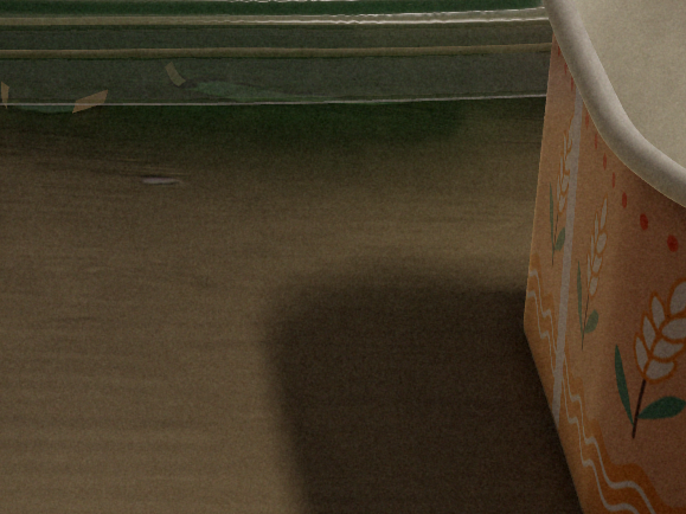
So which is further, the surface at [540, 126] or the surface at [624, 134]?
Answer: surface at [540, 126]
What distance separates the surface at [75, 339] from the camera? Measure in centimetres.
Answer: 43.0
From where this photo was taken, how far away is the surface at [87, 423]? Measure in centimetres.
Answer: 41.0
